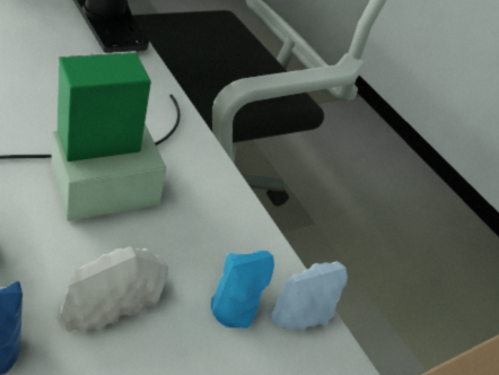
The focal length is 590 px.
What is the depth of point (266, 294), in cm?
61.0
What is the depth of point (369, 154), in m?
2.034
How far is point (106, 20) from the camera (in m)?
0.901
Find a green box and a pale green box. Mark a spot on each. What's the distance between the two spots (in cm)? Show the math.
Green box: at (105, 110), depth ≈ 57.8 cm
Pale green box: at (114, 176), depth ≈ 60.6 cm
Offset across the image ≈ 6.6 cm
Depth offset = 60.6 - 57.8 = 2.8 cm
Distance = √(offset across the image² + depth offset²) = √(6.6² + 2.8²) = 7.2 cm
